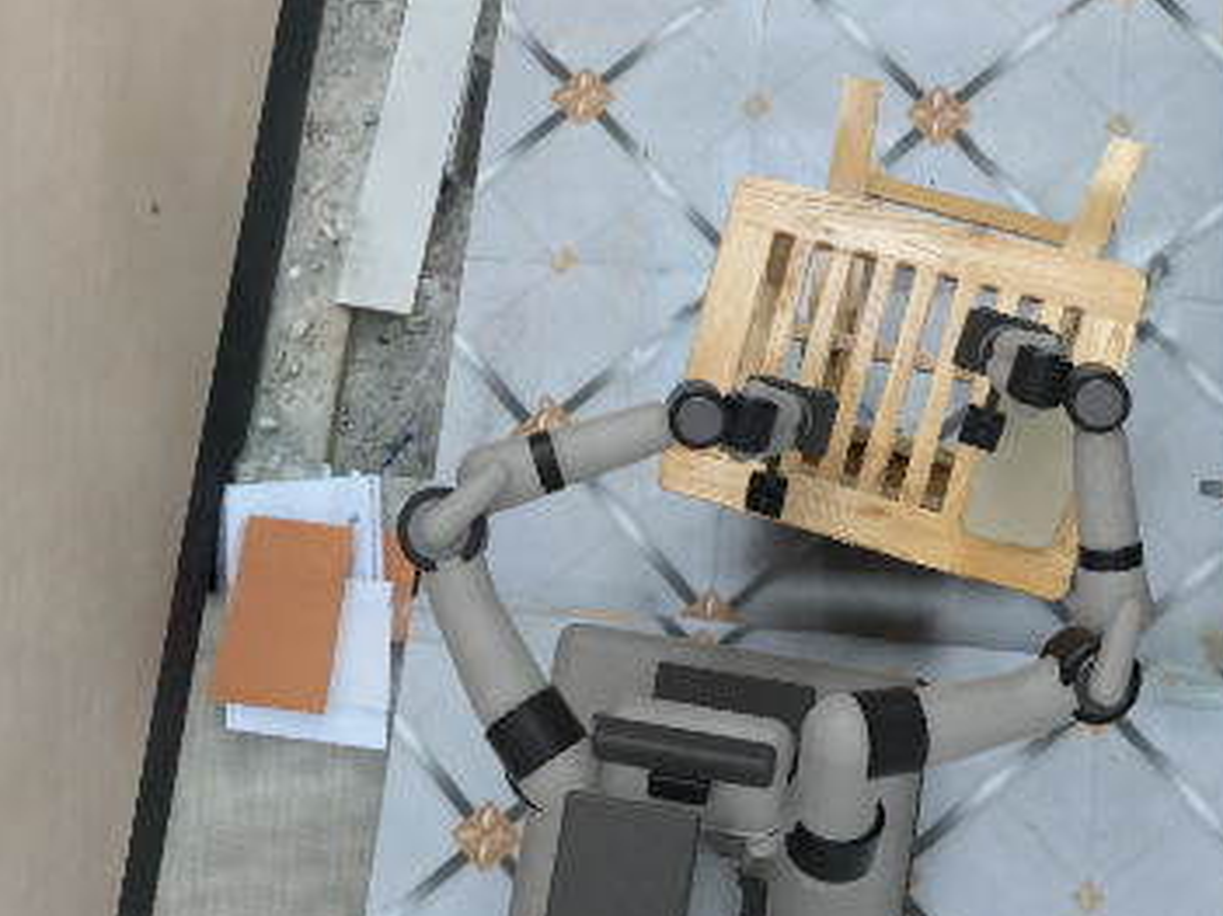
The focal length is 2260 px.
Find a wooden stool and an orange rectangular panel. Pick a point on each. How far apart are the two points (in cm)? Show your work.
Wooden stool: at (778, 235), depth ≈ 259.6 cm
Orange rectangular panel: at (290, 597), depth ≈ 308.5 cm
Gap across the image ≈ 78.6 cm
Depth gap = 308.5 - 259.6 = 48.9 cm
Total distance = √(gap across the image² + depth gap²) = √(78.6² + 48.9²) = 92.6 cm
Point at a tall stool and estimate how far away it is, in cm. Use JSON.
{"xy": [848, 172], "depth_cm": 288.4}
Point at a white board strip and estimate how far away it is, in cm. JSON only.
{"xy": [405, 214], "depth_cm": 337.9}
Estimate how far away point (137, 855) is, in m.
2.928
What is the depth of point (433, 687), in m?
3.048
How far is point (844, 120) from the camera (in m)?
2.893
